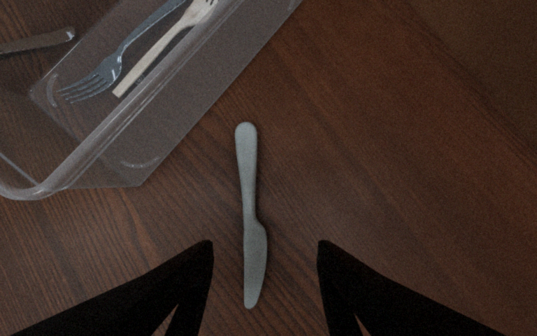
The table knife at (x=252, y=285) is the target. How far do I shift sideways and vertically to align?
Options: left 0.013 m, then down 0.095 m | left 0.013 m, then up 0.095 m
=> left 0.013 m, then down 0.095 m
The metal fork at (x=114, y=69) is to the right of the end effector, true?
Options: No | Yes
=> No
Does the spot at (x=117, y=218) appear on the right-hand side relative to the gripper?
Options: No | Yes
=> No
I'd like to know the vertical offset, gripper frame, from my fingers' line to the metal fork at (x=114, y=69).
Options: up 0.095 m | down 0.095 m
=> up 0.095 m
